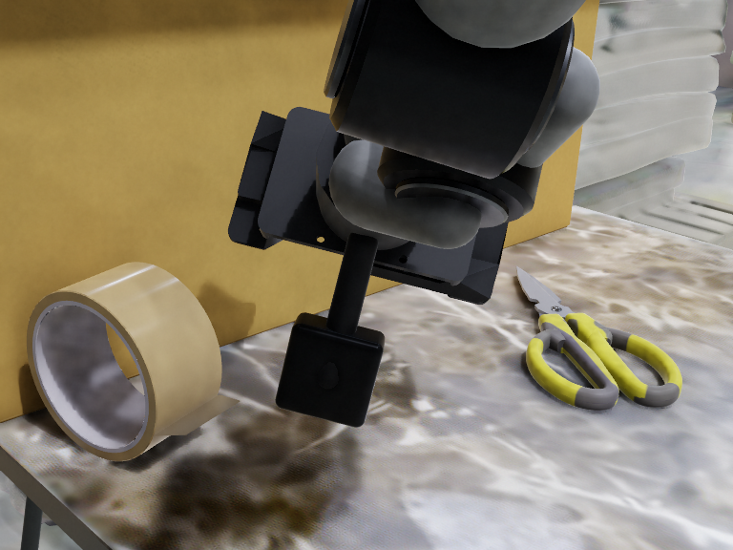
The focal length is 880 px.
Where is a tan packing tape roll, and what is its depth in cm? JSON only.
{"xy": [150, 311], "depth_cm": 42.3}
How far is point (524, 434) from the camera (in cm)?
48.9
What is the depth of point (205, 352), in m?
0.440
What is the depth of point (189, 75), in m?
0.493
